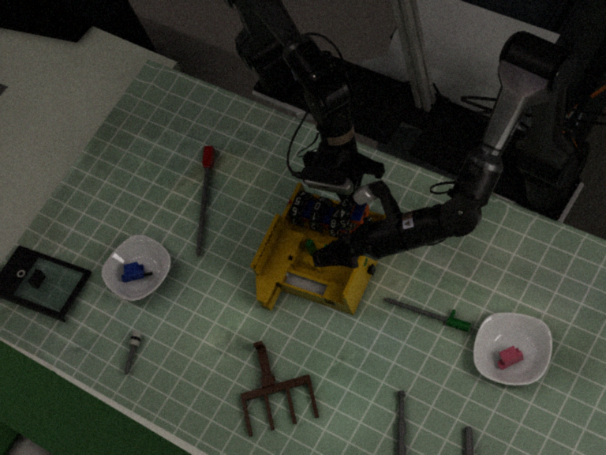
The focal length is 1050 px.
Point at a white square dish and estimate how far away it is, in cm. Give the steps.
Pixel: (112, 277)
Endpoints: (112, 292), (160, 244)
Size in pixels = √((160 - 112)² + (292 - 244)²) = 68 px
Real size ≈ 12.7 cm
Depth = focal length × real size / size in pixels = 1050 × 12.7 / 68 = 196.1 cm
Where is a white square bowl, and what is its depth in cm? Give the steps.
Pixel: (506, 336)
Endpoints: (474, 342), (551, 355)
Size in pixels = √((551 - 474)² + (355 - 342)²) = 78 px
Real size ≈ 12.8 cm
Depth = focal length × real size / size in pixels = 1050 × 12.8 / 78 = 172.3 cm
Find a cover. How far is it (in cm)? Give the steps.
Pixel: (46, 276)
Endpoints: (31, 309), (51, 256)
Size in pixels = √((51 - 31)² + (309 - 256)²) = 57 px
Real size ≈ 11.6 cm
Depth = focal length × real size / size in pixels = 1050 × 11.6 / 57 = 213.7 cm
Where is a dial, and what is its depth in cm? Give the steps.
Pixel: (316, 222)
Endpoints: (313, 230), (326, 197)
Size in pixels = √((326 - 313)² + (230 - 197)²) = 35 px
Real size ≈ 6.6 cm
Depth = focal length × real size / size in pixels = 1050 × 6.6 / 35 = 198.0 cm
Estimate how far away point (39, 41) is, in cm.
236.3
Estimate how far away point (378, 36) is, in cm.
309.7
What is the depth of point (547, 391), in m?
1.740
